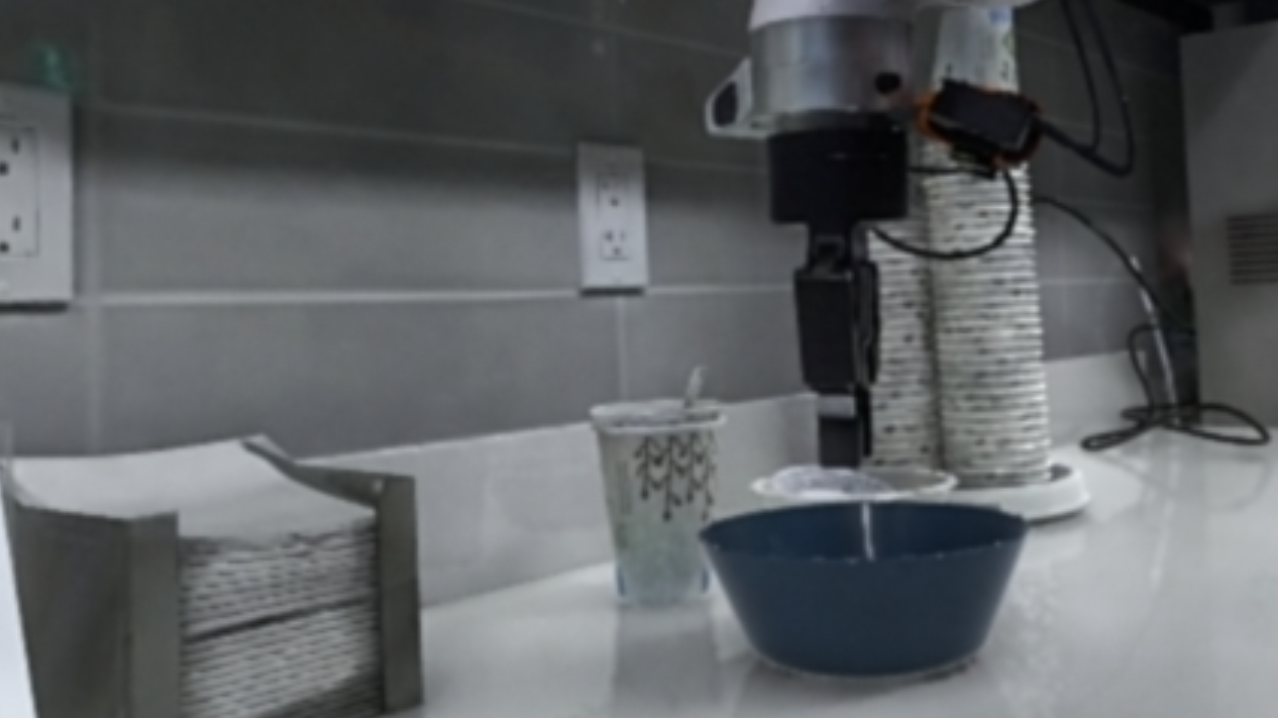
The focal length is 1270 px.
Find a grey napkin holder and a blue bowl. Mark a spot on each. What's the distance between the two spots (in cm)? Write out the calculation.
Grey napkin holder: at (107, 601), depth ~ 52.5 cm
Blue bowl: at (801, 604), depth ~ 61.3 cm
Offset across the image ~ 28.9 cm
Depth offset = 61.3 - 52.5 = 8.8 cm
Straight-line distance = sqrt(offset across the image**2 + depth offset**2) = sqrt(28.9**2 + 8.8**2) = 30.2 cm
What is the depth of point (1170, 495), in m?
1.165
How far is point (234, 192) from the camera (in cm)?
76.3
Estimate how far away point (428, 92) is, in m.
0.879
